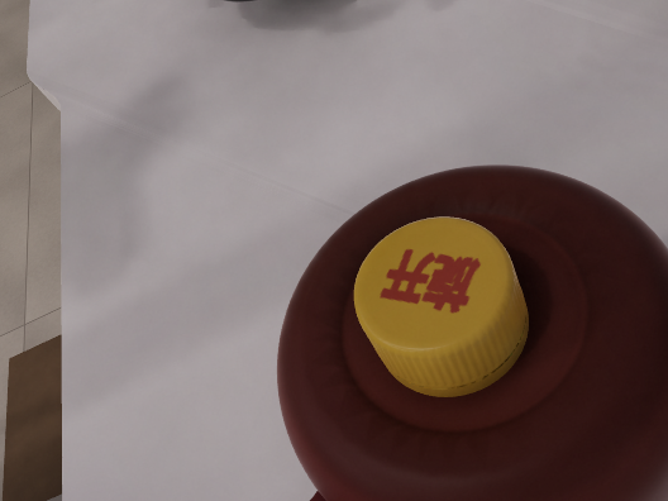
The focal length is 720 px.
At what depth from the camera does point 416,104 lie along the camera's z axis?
310mm

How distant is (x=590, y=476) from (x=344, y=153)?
0.21 metres

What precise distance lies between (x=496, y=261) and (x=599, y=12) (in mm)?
216

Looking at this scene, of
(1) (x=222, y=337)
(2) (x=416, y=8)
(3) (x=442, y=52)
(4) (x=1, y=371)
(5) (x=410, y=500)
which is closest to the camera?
(5) (x=410, y=500)

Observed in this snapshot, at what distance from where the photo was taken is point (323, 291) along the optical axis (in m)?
0.16

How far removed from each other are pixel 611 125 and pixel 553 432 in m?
0.17

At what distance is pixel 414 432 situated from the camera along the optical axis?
135mm

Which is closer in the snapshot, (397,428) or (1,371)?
(397,428)

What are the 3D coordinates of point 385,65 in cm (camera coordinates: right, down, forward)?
(2.4, -8.5, 33.1)

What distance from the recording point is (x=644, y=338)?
5.06 inches

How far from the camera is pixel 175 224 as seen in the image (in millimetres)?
323

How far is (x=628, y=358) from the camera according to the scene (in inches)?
5.01

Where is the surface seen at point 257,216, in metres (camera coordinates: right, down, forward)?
(-0.033, -0.014, 0.307)

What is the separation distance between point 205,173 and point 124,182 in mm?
47

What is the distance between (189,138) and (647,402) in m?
0.27

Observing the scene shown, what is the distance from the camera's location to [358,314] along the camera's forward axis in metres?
0.13

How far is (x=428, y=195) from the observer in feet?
0.54

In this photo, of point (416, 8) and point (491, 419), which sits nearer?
point (491, 419)

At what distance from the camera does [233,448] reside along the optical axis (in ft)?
0.82

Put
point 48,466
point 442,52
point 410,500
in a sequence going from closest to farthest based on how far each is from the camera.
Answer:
1. point 410,500
2. point 442,52
3. point 48,466

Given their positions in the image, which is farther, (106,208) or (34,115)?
(34,115)

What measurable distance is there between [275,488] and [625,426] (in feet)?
0.46

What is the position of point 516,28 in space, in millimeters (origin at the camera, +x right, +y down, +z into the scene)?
(80, -97, 314)
